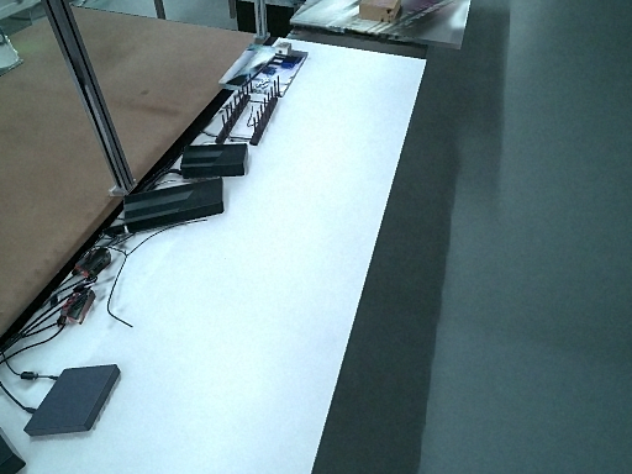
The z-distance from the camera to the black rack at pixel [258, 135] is one hundred sixty-six centimetres.
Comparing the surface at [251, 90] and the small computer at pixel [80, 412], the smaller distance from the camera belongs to the small computer at pixel [80, 412].
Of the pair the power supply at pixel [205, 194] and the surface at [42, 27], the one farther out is the surface at [42, 27].
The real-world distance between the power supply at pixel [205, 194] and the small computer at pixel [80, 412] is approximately sixty-eight centimetres.
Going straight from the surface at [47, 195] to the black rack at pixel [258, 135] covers seventy centimetres.
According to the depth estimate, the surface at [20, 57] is two hundred five centimetres from the camera.
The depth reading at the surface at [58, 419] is ninety-four centimetres.
